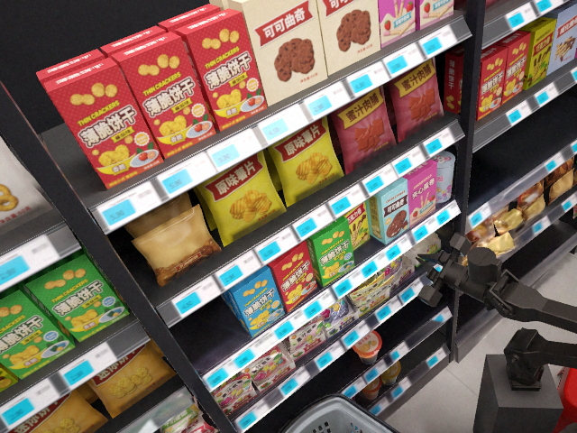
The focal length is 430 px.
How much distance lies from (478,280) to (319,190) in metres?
0.399

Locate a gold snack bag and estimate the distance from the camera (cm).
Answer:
[508,244], 134.2 cm

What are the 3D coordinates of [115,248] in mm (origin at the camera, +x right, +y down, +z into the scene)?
(-351, 65, 866)

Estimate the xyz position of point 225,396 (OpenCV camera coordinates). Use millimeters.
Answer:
(-143, 409, 968)

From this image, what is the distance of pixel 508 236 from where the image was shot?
135.2 centimetres

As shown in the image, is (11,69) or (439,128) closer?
(11,69)

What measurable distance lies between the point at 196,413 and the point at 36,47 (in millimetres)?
814

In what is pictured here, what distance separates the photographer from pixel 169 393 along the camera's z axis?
2.809 feet

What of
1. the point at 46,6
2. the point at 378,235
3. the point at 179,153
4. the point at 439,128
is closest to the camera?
the point at 179,153

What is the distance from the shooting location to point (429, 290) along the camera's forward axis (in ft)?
3.324

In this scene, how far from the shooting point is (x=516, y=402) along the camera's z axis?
3.355ft

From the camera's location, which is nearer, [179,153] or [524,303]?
[179,153]

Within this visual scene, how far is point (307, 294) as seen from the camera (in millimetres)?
968

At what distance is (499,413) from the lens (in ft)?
3.432

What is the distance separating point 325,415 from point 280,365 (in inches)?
10.87

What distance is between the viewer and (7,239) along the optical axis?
56.3cm

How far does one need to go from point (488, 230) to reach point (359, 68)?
882 mm

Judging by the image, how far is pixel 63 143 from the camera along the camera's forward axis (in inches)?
29.67
